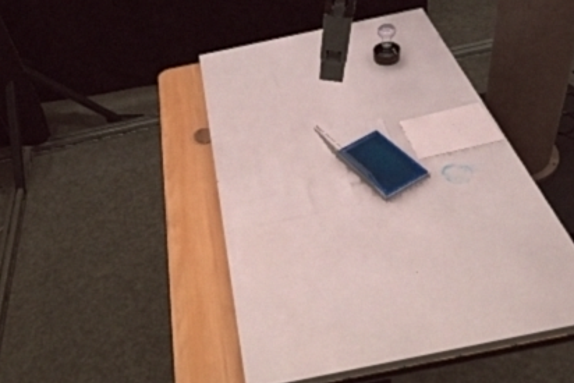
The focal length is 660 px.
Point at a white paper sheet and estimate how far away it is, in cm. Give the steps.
Pixel: (466, 131)
Edges: (408, 140), (491, 121)
Size in pixels = √((491 − 408)² + (140 − 121)²) = 85 px
Real size ≈ 14.7 cm
Distance from the camera = focal length × real size / size in pixels = 660 × 14.7 / 85 = 114.1 cm
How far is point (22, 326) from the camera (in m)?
1.735
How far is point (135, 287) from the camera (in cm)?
176.9
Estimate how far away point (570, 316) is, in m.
0.862
